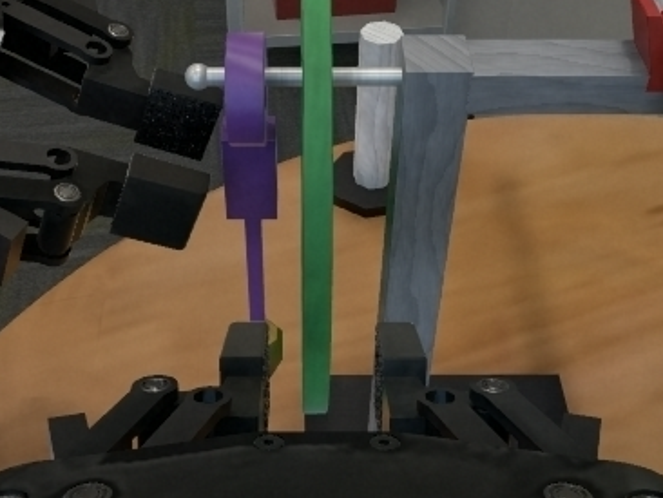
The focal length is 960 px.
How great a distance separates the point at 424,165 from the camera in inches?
8.30

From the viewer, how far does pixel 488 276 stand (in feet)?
1.284

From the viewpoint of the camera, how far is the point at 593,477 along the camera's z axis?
0.411 feet

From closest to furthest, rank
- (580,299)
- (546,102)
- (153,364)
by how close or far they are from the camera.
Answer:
1. (546,102)
2. (153,364)
3. (580,299)

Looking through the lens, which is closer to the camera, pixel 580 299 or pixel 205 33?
pixel 580 299

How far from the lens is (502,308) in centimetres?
37.9

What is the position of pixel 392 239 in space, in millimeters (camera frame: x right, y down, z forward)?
(14, -2, 227)

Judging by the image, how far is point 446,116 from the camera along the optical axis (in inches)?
7.94

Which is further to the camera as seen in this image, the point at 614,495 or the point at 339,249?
the point at 339,249

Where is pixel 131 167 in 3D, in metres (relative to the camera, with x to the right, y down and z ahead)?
(-0.041, -0.017, 0.196)

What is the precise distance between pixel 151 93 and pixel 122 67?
11 millimetres

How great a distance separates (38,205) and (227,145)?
4.5 centimetres

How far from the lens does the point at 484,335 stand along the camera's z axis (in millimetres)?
369

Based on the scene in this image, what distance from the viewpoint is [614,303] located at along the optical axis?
0.382 m

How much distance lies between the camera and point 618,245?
0.406 metres

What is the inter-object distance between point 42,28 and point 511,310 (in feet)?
0.737

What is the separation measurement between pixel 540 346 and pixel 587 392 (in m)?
0.025
